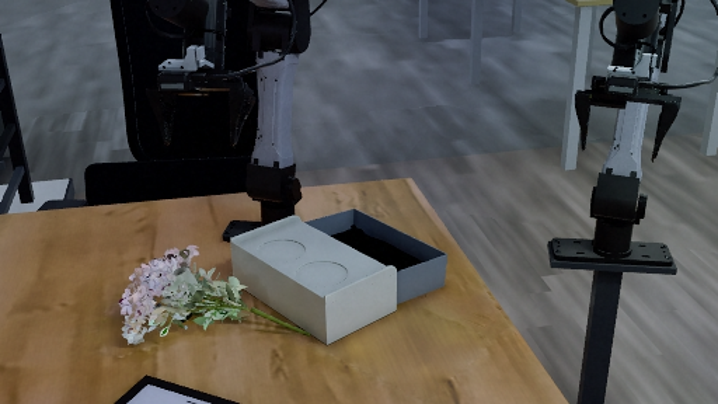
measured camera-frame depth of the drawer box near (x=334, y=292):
1.18m
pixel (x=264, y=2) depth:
1.31m
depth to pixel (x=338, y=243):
1.34m
